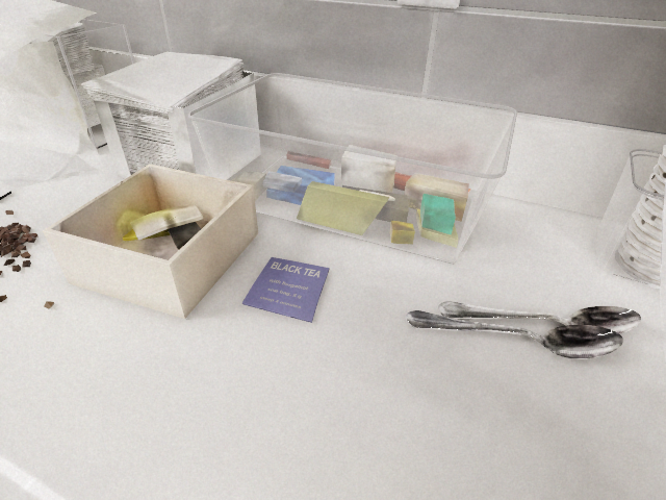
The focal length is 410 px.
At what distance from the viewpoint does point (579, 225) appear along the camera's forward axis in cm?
49.6

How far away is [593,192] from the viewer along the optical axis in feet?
1.628

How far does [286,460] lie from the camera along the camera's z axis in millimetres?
267

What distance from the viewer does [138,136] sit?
1.687 feet

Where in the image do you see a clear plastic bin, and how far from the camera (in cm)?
[284,170], 43.1 cm

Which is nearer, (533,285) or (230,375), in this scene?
(230,375)

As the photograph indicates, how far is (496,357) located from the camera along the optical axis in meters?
0.336

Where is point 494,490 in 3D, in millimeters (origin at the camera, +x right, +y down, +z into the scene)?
(100, 149, 256)

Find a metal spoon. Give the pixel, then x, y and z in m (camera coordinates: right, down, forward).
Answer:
(596, 317), at (0.235, 0.060, 0.366)

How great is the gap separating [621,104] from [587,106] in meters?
0.032

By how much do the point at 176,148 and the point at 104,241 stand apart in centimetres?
14.1

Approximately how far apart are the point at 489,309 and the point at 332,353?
150 millimetres

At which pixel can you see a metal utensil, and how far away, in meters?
(597, 345), 0.336 meters

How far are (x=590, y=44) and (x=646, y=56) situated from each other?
0.054m

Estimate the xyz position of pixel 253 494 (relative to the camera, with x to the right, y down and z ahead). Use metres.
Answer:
(-0.048, 0.148, 0.250)

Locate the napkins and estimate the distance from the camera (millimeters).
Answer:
(183, 78), 510 millimeters

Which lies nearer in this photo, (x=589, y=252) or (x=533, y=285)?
(x=533, y=285)

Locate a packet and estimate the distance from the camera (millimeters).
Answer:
(160, 222), 430 millimeters

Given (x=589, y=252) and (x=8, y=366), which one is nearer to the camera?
(x=8, y=366)

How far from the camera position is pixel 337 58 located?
0.544 m

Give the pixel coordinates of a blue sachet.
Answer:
[300,284]

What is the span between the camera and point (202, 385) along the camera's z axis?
0.309m

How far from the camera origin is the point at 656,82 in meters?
0.424
